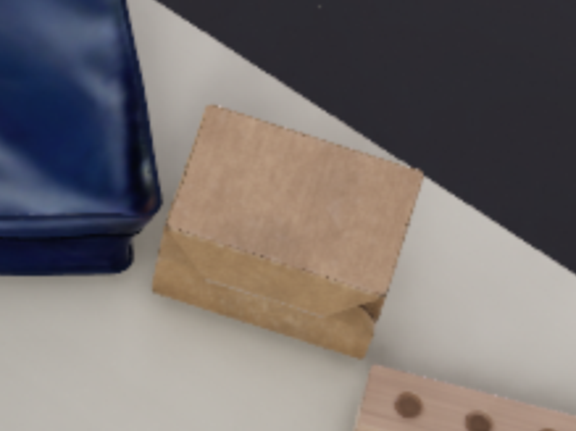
Q: How much farther off is point (482, 3) than the closed brown cardboard box at pixel (280, 258) in feet? Use a full sentence.
A: Relative to the camera, point (482, 3) is deeper than the closed brown cardboard box at pixel (280, 258) by 1.9ft.
Q: Give me the difference in range between point (511, 166) and point (261, 137), the first being farther. In feet, please. Use a full sentence.
A: Point (511, 166) is farther from the camera than point (261, 137) by 1.7ft.
Q: Guess how far point (309, 353) is from the lens. In feet, please. Use a full sentence.
A: From the viewpoint of this photo, point (309, 353) is 5.2ft away.
Q: What is the distance between the camera and point (453, 256) in feet? Use a full sentence.
A: Seen from the camera, point (453, 256) lies at a depth of 5.3ft.
Q: the depth at point (35, 22) in feet? Use a full sentence.
A: Along the camera's viewing axis, point (35, 22) is 5.1ft out.
Q: need distance point (482, 3) to the closed brown cardboard box at pixel (280, 258)
In feet, please. Use a full sentence.
A: Between point (482, 3) and the closed brown cardboard box at pixel (280, 258), the distance is 2.0ft.
